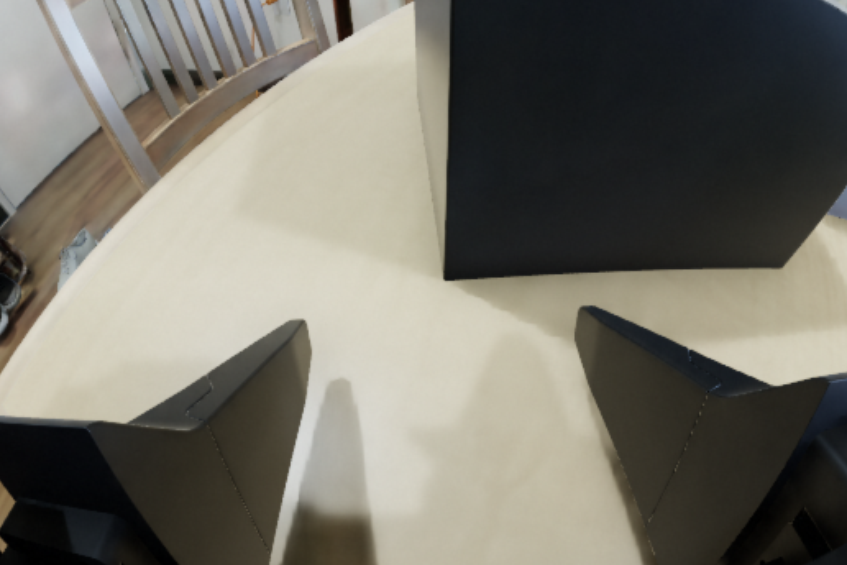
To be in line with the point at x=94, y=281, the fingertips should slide 5in left.
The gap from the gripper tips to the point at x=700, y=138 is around 3in.
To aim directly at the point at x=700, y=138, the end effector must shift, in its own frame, up.
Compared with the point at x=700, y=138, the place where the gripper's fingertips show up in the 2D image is lower.
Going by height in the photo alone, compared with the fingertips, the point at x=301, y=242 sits higher.
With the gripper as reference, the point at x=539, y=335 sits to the right.
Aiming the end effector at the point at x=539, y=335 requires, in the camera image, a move down.
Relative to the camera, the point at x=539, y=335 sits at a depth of 5in.
